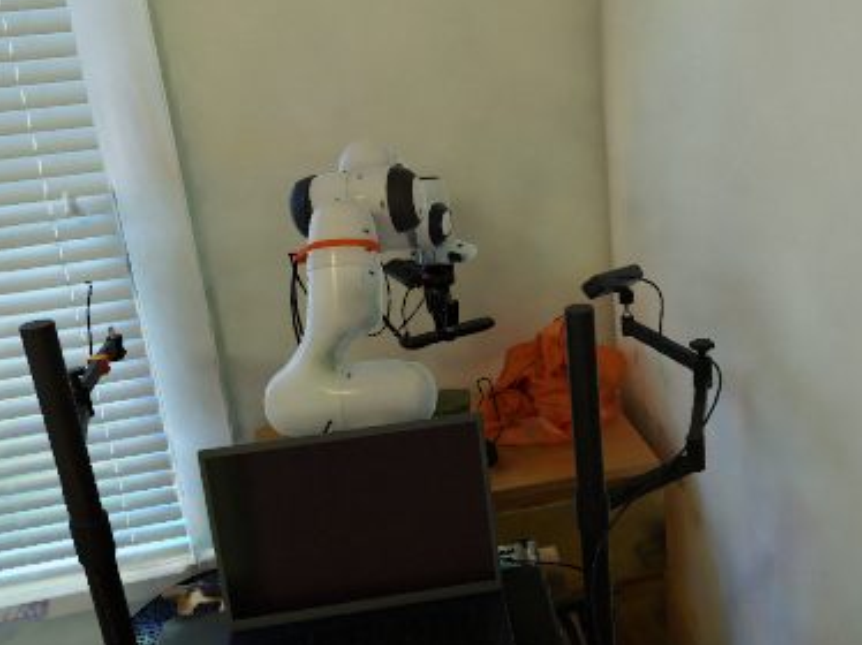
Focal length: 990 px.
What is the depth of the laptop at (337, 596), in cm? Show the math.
Physical span ≈ 35.0 cm
Endpoints: (225, 614), (502, 572)
Apparent span = √((502 − 225)² + (614 − 572)²) = 280 px
Depth = focal length × physical span / apparent span = 990 × 35.0 / 280 = 123.8 cm
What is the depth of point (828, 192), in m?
1.260
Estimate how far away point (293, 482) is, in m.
1.222
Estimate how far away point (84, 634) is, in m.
2.340
